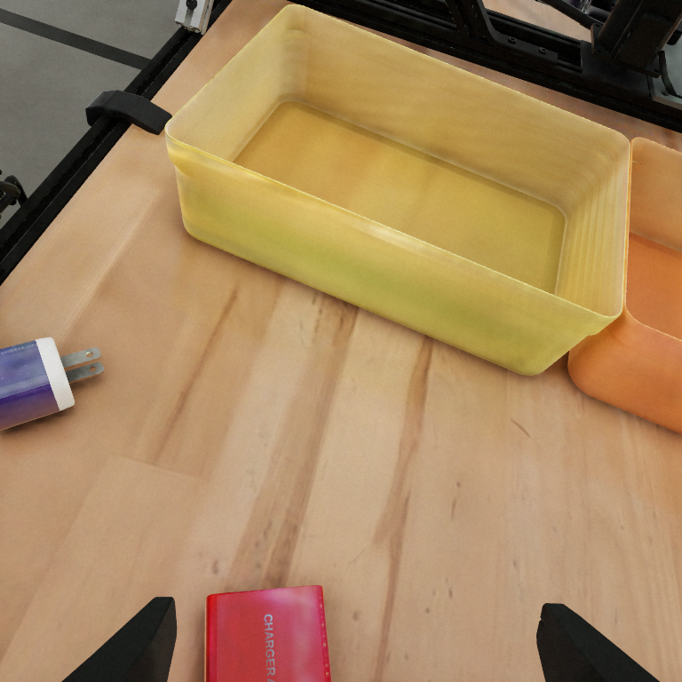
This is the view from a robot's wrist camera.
Input: Identify whichever of the yellow bin at [455, 154] and the spot at pixel [657, 671] lies farther from the camera.
Output: Of the yellow bin at [455, 154] and the spot at pixel [657, 671], the one farther from the camera is the yellow bin at [455, 154].
Input: Which of the spot at pixel [25, 481] or the spot at pixel [546, 132] is the shorter distance from the camera?
Output: When the spot at pixel [25, 481] and the spot at pixel [546, 132] are compared by distance to the camera, the closer is the spot at pixel [25, 481].
Input: the camera and the spot at pixel [526, 344] more than 500 mm apart? True or false?
Output: false
Input: what is distance between the spot at pixel [11, 630] and the yellow bin at [455, 154]
Output: The distance of the spot at pixel [11, 630] from the yellow bin at [455, 154] is about 393 mm.
Input: I want to know how far the spot at pixel [146, 606] is from the camera.
Output: The spot at pixel [146, 606] is at a depth of 118 mm.
